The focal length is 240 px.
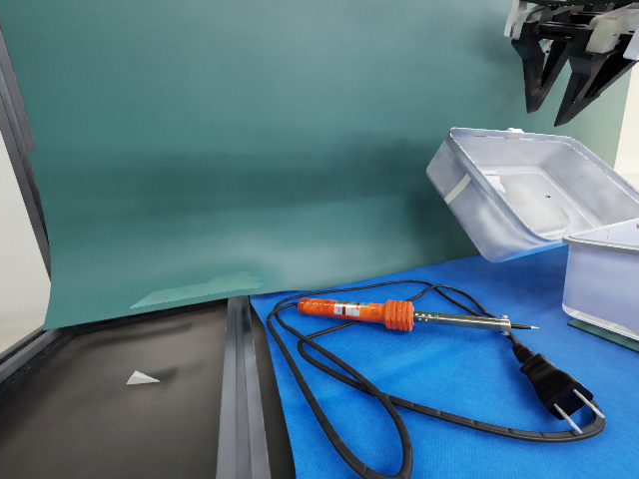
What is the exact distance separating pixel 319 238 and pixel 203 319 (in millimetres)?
167

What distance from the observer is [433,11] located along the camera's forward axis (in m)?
0.34

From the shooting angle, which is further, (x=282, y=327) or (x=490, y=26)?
(x=490, y=26)

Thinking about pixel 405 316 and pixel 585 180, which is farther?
pixel 585 180

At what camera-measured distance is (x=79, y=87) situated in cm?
25.2

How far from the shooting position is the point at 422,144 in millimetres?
378

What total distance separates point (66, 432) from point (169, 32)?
0.34m

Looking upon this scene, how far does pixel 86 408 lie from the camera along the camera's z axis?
172 mm

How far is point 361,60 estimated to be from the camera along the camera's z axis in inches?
12.80

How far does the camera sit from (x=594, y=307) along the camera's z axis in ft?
0.57

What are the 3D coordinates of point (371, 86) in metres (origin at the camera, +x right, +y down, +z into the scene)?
(0.079, -0.222, 0.335)

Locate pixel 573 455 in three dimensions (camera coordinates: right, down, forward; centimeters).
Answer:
(12.1, 10.3, 10.0)

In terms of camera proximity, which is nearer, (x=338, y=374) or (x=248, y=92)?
(x=338, y=374)

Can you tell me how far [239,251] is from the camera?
0.985 ft

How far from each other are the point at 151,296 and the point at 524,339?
34.9 cm

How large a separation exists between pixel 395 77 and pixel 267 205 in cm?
27.1

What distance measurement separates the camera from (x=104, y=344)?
24.5 cm
